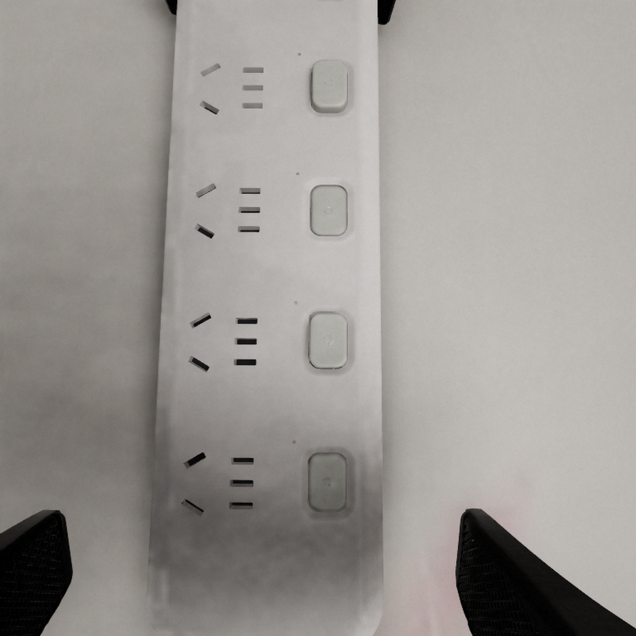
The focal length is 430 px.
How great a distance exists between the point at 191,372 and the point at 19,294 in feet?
0.28

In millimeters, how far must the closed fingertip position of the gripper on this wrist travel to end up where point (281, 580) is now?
24

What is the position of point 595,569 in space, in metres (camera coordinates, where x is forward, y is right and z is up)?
(0.152, 0.098, -0.088)

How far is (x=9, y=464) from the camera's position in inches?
6.20

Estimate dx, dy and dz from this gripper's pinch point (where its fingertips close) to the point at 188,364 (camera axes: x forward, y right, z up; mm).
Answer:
(22, -26, 43)

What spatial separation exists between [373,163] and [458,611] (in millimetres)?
157

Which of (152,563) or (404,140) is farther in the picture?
(404,140)

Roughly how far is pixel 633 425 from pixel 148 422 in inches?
6.99

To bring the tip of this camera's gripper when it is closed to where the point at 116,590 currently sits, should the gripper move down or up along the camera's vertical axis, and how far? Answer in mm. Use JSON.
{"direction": "down", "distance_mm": 39}

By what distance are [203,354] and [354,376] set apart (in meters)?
0.05

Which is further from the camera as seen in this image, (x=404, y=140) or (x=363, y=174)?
(x=404, y=140)

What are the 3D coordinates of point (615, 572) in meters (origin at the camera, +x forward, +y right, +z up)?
(0.152, 0.105, -0.090)

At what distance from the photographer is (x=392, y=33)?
0.18 meters

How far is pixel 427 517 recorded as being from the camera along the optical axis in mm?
155

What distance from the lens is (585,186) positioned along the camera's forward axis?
0.17m

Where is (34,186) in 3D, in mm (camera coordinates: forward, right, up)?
(171, -112, 52)

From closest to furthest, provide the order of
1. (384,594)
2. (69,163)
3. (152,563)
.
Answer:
(152,563), (384,594), (69,163)

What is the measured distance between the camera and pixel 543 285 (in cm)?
16.5

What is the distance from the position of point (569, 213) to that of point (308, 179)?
0.344 feet

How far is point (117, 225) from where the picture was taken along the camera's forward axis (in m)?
0.17

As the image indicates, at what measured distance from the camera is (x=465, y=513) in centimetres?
10.6

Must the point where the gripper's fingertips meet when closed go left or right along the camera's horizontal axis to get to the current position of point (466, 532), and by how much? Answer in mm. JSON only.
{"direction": "right", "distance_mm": 49}

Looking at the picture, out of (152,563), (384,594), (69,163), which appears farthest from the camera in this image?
(69,163)

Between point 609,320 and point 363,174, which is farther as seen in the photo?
point 609,320

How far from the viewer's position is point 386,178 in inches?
6.71

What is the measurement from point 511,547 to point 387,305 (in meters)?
0.09

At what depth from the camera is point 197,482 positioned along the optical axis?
5.05 inches
